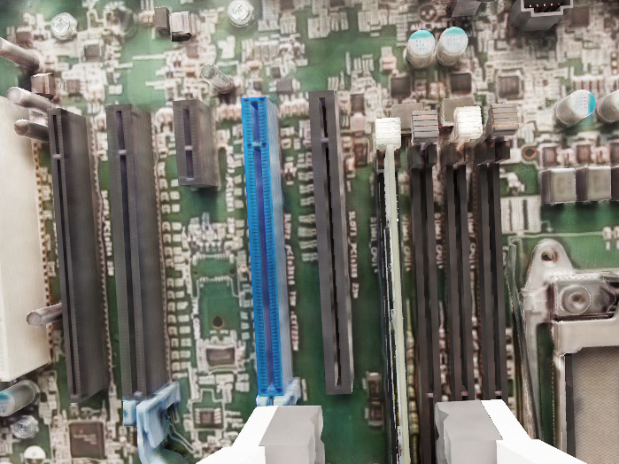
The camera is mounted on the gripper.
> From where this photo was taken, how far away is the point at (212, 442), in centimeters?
12.8 centimetres
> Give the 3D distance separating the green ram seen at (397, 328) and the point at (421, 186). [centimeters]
4.8 centimetres
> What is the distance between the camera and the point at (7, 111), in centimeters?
12.6 centimetres
